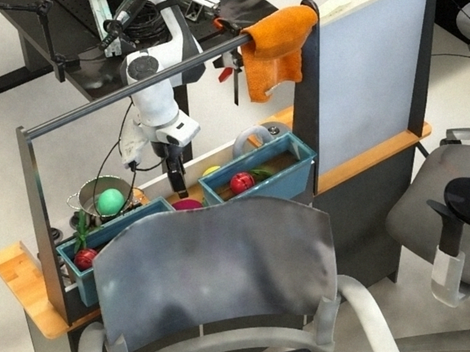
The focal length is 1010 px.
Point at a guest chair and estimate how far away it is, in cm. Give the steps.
Location: (260, 232)
Edge pixels: (85, 328), (388, 328)
Apparent span = 388 - 85 = 303 px
Physical span ~ 61.2 cm
Depth = focal length * physical span / apparent span = 1010 * 61.2 / 303 = 204.0 cm
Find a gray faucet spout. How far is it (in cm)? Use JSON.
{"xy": [263, 134], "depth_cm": 227.9}
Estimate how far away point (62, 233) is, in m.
2.325
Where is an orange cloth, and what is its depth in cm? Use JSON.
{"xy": [263, 55], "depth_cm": 203.9}
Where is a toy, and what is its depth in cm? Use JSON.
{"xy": [240, 180], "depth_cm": 220.7}
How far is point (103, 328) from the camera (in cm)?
206.3
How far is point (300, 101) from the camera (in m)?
2.273
